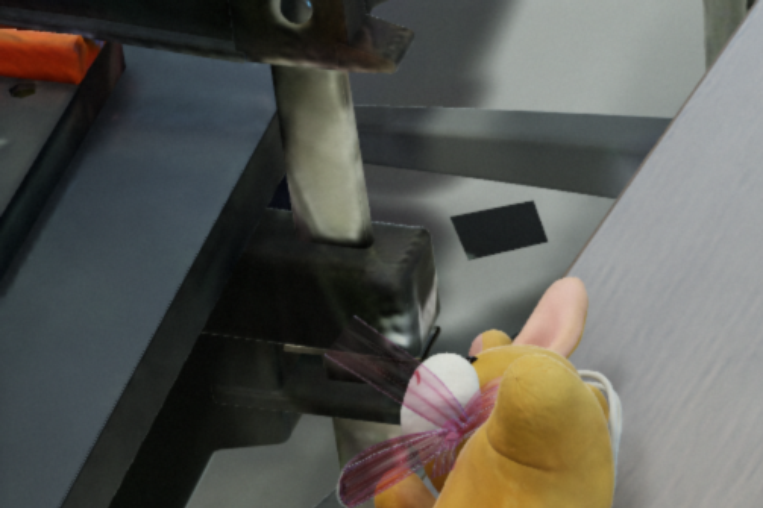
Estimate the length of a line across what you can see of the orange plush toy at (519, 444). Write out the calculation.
True size ~ 5.1 cm
Edge pixels: (362, 450), (620, 441)
Size in the image = sqrt((620 - 362)**2 + (450 - 441)**2) = 258 px
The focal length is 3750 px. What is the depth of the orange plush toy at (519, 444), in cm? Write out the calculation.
Depth = focal length * true size / size in the image = 3750 * 5.1 / 258 = 74.1 cm
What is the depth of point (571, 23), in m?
2.294
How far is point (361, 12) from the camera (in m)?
0.812
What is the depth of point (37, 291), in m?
0.784
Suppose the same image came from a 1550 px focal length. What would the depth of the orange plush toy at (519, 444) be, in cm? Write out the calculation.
Depth = focal length * true size / size in the image = 1550 * 5.1 / 258 = 30.6 cm
